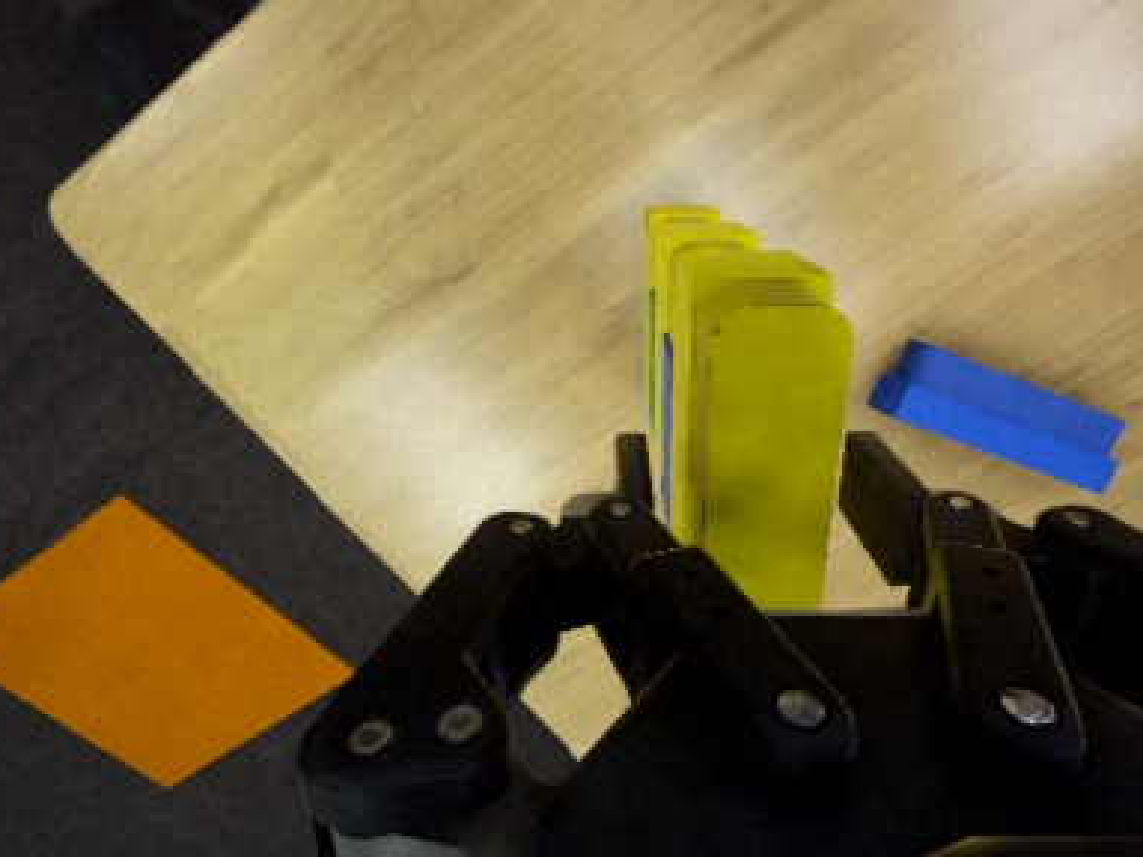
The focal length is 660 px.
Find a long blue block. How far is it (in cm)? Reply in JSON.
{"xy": [953, 400], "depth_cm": 32.5}
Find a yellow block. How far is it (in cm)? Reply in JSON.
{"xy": [772, 513], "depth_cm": 14.1}
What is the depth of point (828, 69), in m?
0.295
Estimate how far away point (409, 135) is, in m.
0.301
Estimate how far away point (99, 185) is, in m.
0.306
